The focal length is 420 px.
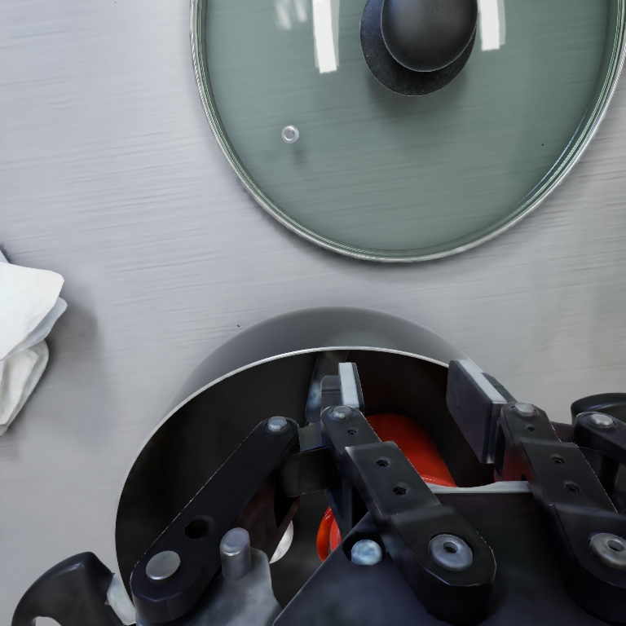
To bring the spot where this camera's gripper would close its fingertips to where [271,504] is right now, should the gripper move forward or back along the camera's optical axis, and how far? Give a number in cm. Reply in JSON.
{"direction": "back", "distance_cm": 6.5}

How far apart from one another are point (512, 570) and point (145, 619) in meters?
0.063

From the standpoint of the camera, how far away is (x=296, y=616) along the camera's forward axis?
6.6 centimetres

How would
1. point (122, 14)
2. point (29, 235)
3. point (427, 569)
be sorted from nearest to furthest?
point (427, 569)
point (122, 14)
point (29, 235)

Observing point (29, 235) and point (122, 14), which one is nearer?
point (122, 14)

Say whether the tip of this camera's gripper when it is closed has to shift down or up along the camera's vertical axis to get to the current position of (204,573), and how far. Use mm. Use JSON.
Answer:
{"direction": "down", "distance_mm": 19}

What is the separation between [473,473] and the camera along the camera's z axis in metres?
0.319

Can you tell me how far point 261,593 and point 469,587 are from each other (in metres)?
0.037

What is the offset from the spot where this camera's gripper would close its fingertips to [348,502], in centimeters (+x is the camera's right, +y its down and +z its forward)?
(-2.7, 1.8, -6.9)

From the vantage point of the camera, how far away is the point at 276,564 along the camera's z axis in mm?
339

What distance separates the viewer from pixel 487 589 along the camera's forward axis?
0.062m

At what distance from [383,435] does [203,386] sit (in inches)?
5.57

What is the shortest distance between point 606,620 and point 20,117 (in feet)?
1.107

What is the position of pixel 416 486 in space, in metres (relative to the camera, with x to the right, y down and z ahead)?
(0.021, 0.035, 0.085)

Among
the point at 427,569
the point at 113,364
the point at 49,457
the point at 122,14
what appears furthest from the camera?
the point at 49,457

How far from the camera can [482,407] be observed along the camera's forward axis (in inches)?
5.22

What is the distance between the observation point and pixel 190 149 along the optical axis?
0.863ft

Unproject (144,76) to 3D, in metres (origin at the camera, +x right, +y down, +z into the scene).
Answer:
(-0.100, -0.141, 0.250)

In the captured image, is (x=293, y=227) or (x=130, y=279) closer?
(x=293, y=227)

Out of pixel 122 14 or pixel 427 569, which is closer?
pixel 427 569

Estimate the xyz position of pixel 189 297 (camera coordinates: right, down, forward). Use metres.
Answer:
(-0.085, -0.011, 0.291)

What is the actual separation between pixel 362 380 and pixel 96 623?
21.5cm

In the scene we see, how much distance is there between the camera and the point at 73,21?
242 millimetres

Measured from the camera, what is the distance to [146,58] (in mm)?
248

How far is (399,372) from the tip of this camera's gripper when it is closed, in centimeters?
14.2

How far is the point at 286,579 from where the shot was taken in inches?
13.14

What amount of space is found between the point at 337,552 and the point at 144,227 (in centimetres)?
25.0
